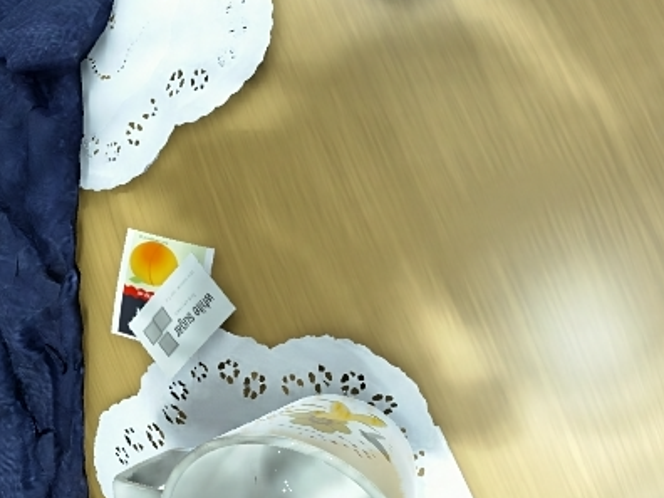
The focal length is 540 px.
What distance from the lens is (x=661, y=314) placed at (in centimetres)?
21.5

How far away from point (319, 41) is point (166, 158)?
10.1 cm

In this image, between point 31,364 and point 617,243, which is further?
point 31,364

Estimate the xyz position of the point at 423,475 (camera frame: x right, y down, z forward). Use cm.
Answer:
(4.1, 11.0, 24.5)

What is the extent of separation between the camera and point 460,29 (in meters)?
0.237

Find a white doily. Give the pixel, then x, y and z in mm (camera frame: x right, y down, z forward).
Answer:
(188, 27), at (-81, -118, 272)

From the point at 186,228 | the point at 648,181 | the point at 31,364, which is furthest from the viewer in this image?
the point at 31,364

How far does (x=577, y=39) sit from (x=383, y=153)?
108 mm

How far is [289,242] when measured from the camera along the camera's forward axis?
260 millimetres

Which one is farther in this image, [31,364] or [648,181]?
[31,364]

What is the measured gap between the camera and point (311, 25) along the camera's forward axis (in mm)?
256

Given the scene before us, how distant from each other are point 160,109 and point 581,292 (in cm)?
23.1

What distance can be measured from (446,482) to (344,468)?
102 mm

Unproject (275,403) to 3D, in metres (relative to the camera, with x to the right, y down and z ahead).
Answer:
(-0.029, 0.076, 0.262)

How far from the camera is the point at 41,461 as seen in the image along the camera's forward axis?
0.290 metres

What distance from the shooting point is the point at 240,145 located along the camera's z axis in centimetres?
26.6

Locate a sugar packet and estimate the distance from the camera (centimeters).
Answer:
(170, 312), 27.1 centimeters

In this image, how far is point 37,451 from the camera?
29.4 centimetres

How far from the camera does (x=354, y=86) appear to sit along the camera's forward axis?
0.821ft
